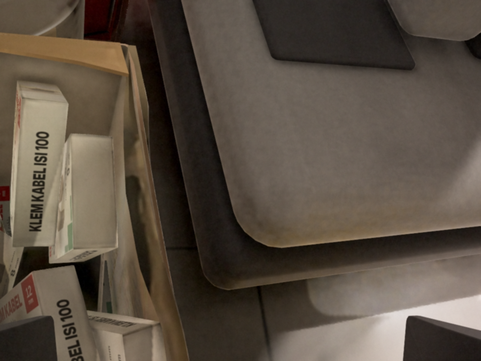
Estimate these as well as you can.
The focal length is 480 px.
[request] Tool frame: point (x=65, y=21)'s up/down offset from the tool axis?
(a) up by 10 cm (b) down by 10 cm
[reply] (a)
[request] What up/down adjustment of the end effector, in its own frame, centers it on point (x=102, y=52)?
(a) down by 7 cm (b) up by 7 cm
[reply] (b)
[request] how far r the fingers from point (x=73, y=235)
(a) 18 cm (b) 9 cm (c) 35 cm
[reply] (a)
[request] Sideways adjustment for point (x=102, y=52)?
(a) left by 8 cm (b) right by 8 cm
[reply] (a)
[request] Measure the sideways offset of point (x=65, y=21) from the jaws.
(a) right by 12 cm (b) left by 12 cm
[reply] (b)
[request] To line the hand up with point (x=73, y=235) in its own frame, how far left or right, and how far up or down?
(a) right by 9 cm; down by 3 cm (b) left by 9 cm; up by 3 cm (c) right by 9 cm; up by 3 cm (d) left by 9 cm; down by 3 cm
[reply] (d)
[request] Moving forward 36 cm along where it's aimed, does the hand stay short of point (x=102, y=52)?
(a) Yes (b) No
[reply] (b)
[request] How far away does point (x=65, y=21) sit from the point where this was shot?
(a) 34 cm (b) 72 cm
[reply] (a)
